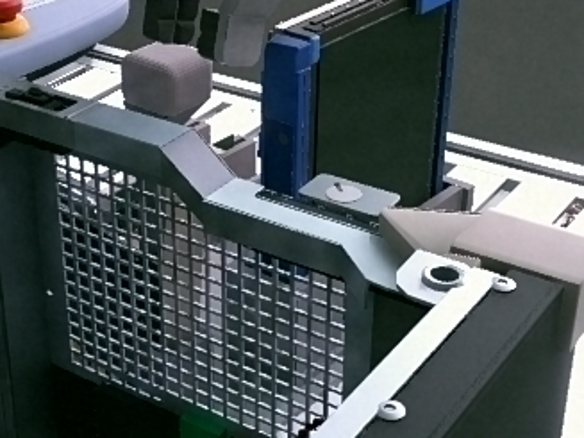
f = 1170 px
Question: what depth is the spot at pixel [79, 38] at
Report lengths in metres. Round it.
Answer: 0.80 m

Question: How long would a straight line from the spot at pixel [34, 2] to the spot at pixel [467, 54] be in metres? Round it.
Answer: 1.31 m

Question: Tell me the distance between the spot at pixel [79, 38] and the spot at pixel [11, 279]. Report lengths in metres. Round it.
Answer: 0.44 m

